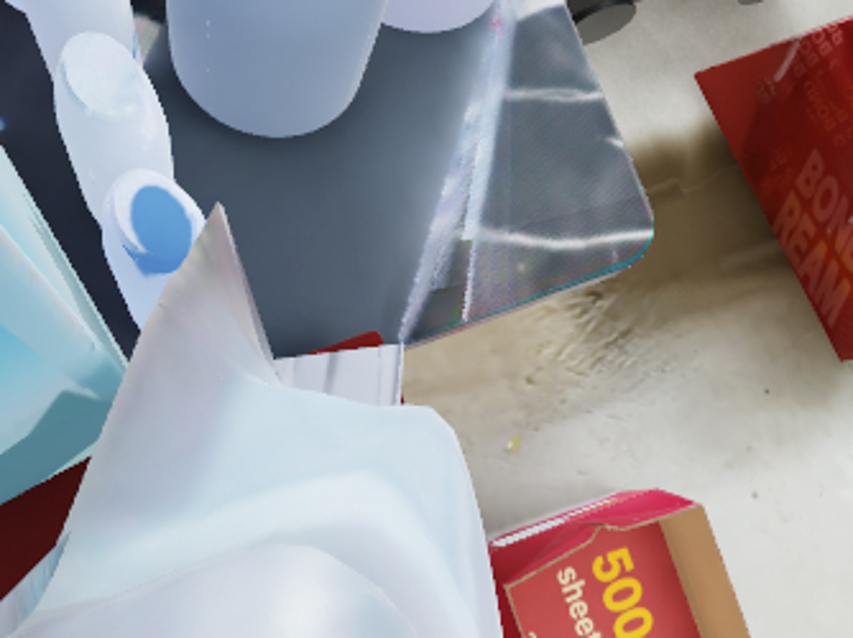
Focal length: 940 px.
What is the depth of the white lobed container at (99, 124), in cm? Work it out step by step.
Real span ≈ 2.7 cm
Opposite edges: (63, 138), (160, 103)
Span in pixels = √((160 - 63)² + (138 - 103)²) = 103 px
Distance from the camera = focal length · real span / span in pixels = 940 · 2.7 / 103 = 24.6 cm
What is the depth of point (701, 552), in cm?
99.4
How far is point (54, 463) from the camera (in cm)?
24.7
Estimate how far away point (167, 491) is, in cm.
16.7
